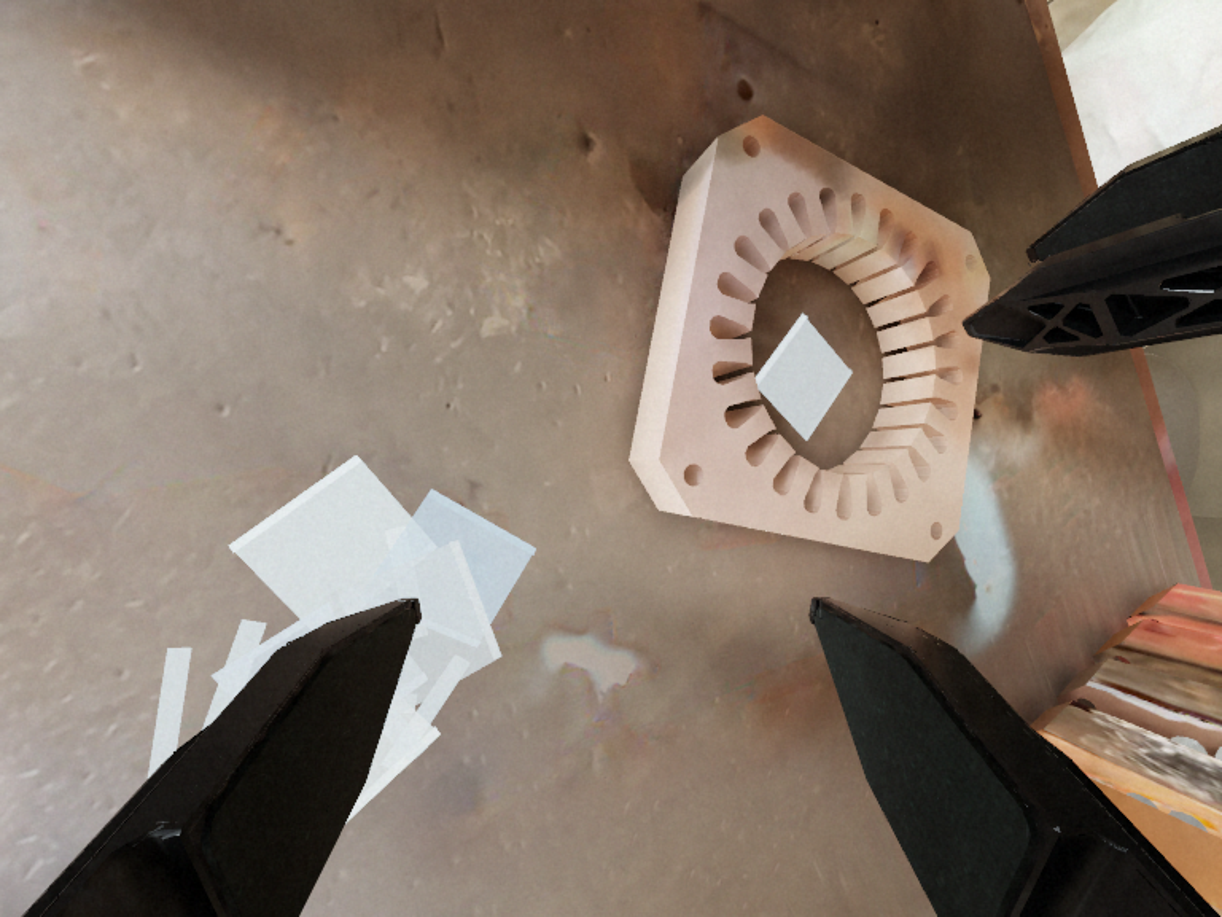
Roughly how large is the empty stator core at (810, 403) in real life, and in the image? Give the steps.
Physical size: about 12.8 cm
Endpoints: (786, 534), (855, 167)
Apparent size = sqrt((855 - 786)^2 + (534 - 167)^2) = 373 px
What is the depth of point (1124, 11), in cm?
81.1
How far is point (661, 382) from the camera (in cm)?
14.8
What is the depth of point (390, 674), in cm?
8.9
